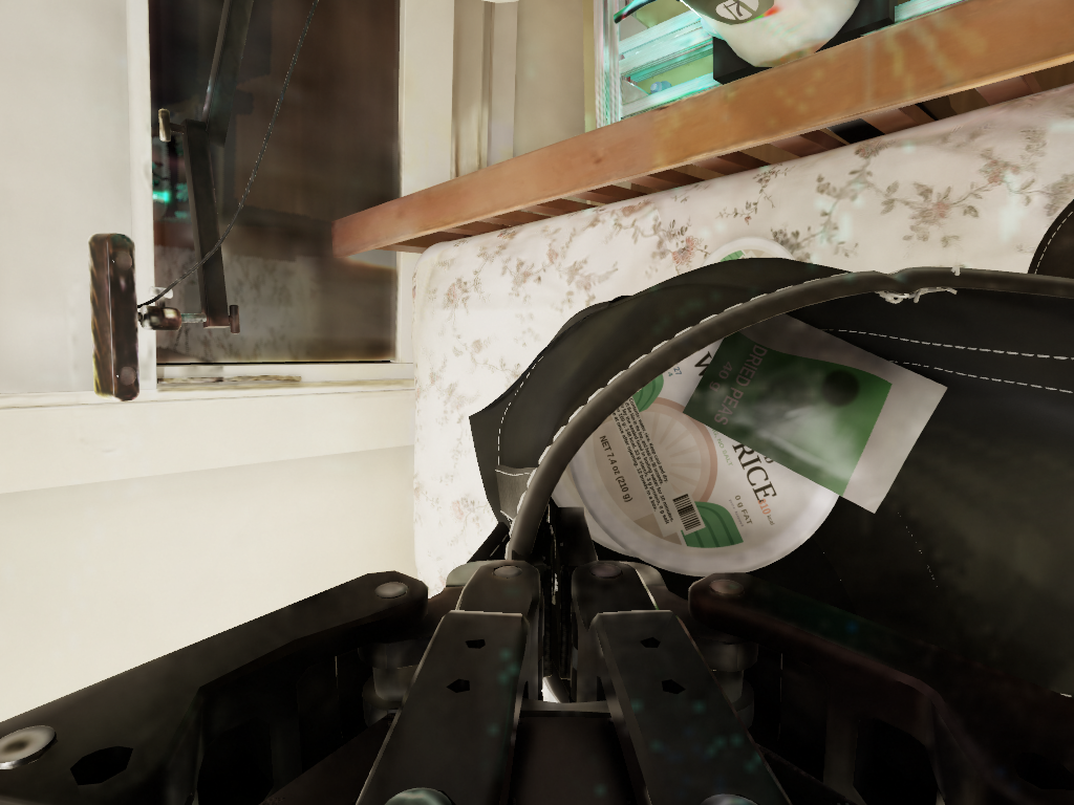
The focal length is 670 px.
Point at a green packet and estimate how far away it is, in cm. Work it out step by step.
Pixel: (827, 381)
Edges: (717, 349), (910, 450)
Size in pixels = √((910 − 717)² + (450 − 349)²) = 218 px
Actual size ≈ 9.8 cm
Depth = focal length × actual size / size in pixels = 670 × 9.8 / 218 = 30.1 cm
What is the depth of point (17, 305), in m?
0.92
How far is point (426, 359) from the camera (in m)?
1.20
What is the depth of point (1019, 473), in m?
0.34
